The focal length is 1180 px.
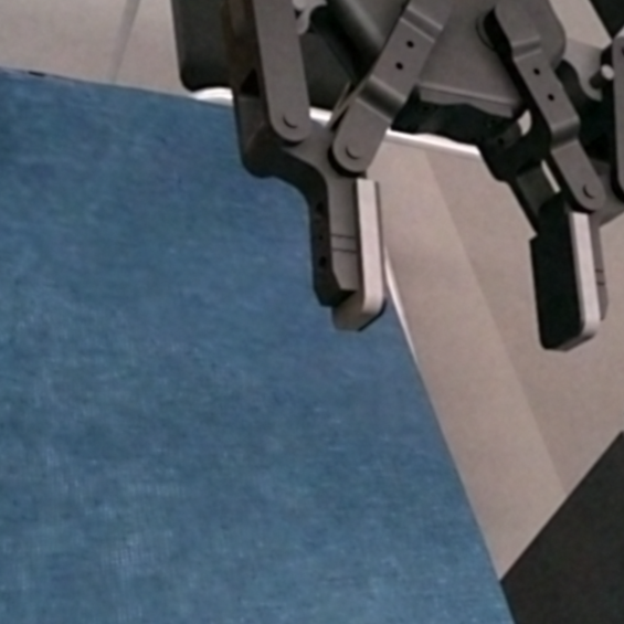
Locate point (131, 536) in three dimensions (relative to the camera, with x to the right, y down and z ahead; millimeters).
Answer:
(-86, 108, 572)

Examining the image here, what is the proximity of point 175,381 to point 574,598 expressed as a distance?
32.6 centimetres

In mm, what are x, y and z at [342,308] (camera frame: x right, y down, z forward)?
(9, -1, 321)

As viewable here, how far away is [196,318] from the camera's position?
0.693m

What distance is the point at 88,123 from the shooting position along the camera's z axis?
31.00 inches

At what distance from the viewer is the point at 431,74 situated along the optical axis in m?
0.342

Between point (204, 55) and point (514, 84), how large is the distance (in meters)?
1.045

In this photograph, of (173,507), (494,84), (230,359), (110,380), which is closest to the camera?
(494,84)

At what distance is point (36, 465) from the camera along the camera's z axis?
1.910 feet

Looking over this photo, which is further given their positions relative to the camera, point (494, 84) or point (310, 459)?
point (310, 459)

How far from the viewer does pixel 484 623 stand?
0.607 m

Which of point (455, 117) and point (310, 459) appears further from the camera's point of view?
point (310, 459)

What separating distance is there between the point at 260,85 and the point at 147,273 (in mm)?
396

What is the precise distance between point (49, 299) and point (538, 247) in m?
0.372

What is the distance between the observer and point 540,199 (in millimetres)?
367

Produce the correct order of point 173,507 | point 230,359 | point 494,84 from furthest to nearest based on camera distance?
1. point 230,359
2. point 173,507
3. point 494,84

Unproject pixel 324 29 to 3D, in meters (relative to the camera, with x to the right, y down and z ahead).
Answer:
(0.004, -0.084, 0.353)

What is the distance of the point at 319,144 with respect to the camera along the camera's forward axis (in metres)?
0.324

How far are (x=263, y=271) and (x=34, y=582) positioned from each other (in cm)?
27.0

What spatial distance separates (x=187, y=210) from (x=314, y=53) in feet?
2.399

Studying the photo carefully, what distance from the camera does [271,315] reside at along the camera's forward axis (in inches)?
28.23

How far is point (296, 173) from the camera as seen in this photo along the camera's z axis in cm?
32.6
